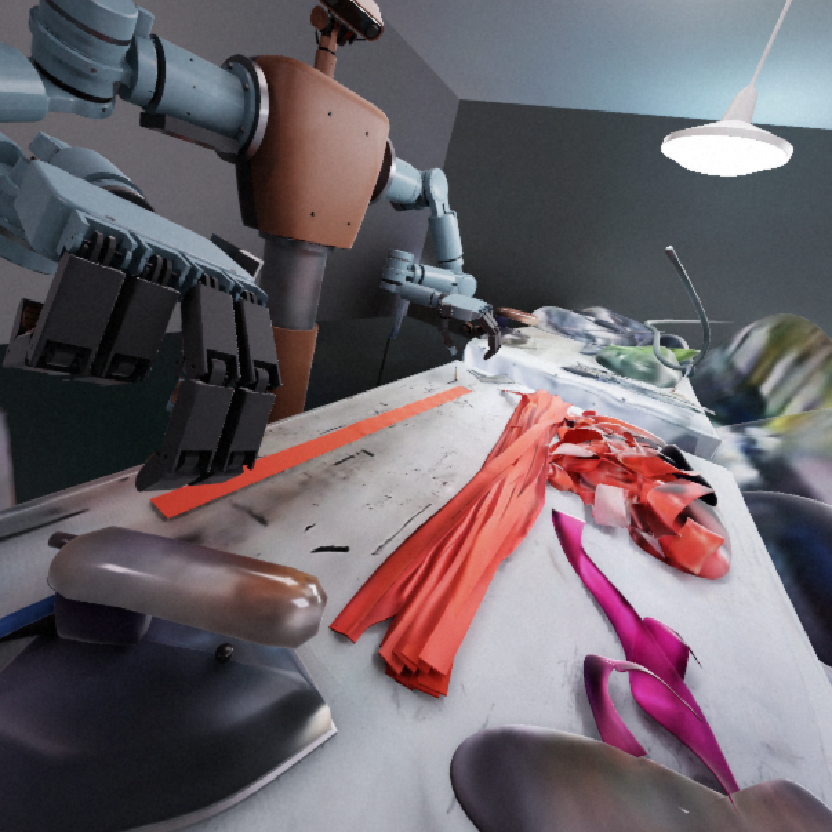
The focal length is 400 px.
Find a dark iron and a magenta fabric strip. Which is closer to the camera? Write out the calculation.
Dark iron: at (35, 767), depth ≈ 18.7 cm
Magenta fabric strip: at (685, 718), depth ≈ 31.3 cm
Comparison: 18.7 < 31.3
Answer: dark iron
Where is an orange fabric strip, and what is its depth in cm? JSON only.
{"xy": [359, 431], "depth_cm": 63.7}
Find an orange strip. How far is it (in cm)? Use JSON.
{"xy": [428, 527], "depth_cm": 43.9}
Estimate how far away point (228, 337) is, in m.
0.213
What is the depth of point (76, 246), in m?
0.172
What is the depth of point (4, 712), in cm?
19.7
